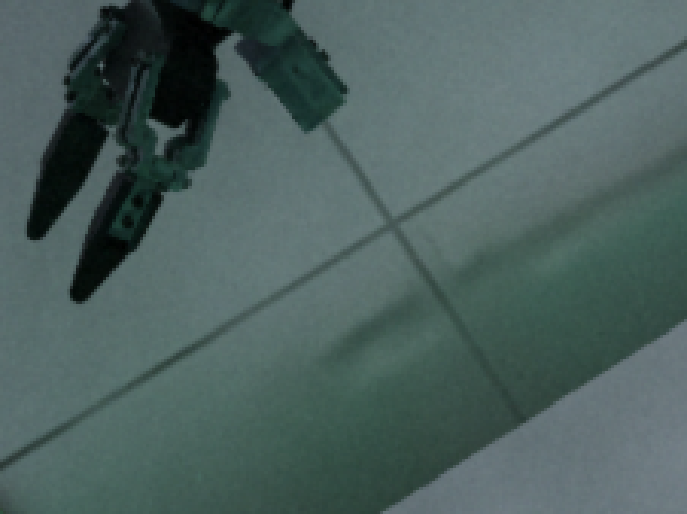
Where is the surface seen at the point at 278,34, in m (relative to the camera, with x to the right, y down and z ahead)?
(-0.028, -0.096, 1.583)

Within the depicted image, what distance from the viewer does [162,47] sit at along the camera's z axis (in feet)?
5.117

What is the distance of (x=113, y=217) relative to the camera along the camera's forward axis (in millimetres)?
1551

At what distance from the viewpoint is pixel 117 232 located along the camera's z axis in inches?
61.19

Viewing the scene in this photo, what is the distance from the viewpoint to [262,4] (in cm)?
157.1

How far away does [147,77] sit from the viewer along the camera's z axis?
60.86 inches

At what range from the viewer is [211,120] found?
1557 mm

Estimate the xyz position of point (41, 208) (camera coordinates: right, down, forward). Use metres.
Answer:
(-0.137, -0.022, 1.646)

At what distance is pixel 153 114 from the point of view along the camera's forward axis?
1.568 metres

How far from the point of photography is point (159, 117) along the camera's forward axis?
1570 mm

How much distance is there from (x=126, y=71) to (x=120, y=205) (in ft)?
0.232

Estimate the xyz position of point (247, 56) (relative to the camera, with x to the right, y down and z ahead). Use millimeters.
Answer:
(-42, -88, 1600)

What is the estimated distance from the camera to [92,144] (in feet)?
5.392
